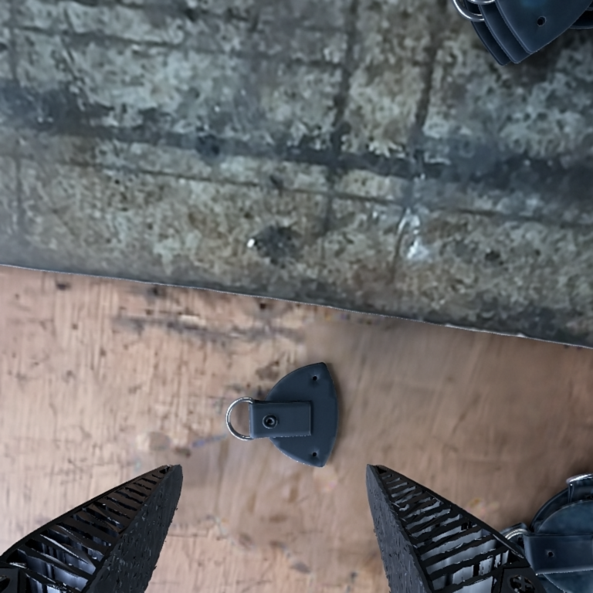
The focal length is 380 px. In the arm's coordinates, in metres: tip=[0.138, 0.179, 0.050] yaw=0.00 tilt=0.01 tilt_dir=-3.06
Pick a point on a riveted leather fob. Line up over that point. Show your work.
Riveted leather fob: at (310, 421)
Spot straight below the gripper: (279, 416)
Error right in the image ≈ 0.013 m
Error up in the image ≈ -0.004 m
Image right, in the arm's axes = (cos(yaw), sin(yaw)) = (cos(0.00), sin(0.00)) = (1.000, 0.000)
Image up, in the arm's axes = (-sin(yaw), cos(yaw)) = (0.000, 1.000)
Move = error right * image right + error up * image up = 0.013 * (1.000, 0.000) + (-0.004) * (0.000, 1.000) = (0.013, -0.004) m
Target = tip + move = (0.138, 0.179) + (0.013, -0.004) = (0.151, 0.175) m
Length of the move = sqrt(0.013^2 + (-0.004)^2) = 0.014 m
Already lined up (within 0.02 m)? 0.014 < 0.02, so yes
